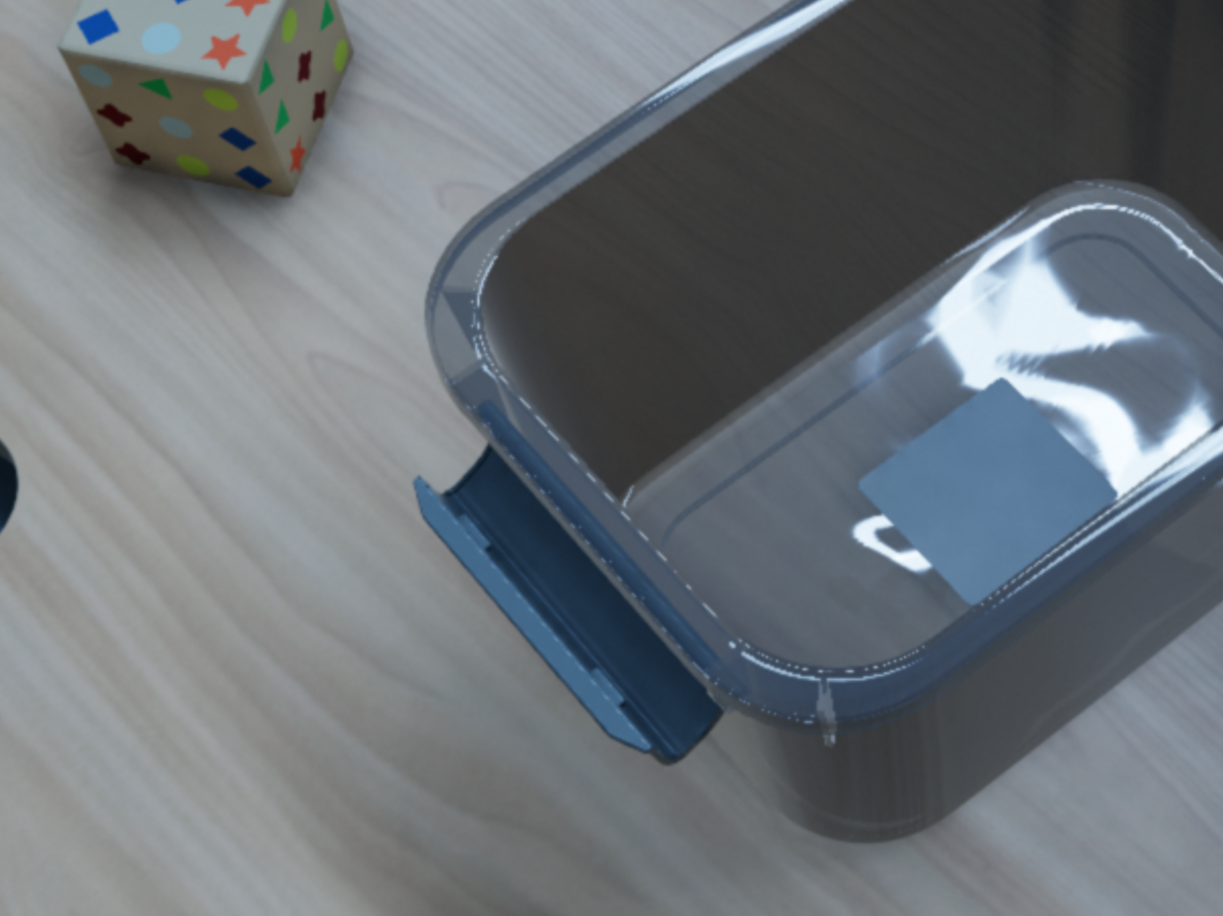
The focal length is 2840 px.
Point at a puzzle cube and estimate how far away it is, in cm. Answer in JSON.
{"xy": [242, 68], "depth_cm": 78.2}
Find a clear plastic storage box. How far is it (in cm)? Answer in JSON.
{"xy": [921, 267], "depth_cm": 80.1}
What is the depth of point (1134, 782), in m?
0.737
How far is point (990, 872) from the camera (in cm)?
72.6
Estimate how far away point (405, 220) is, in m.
0.825
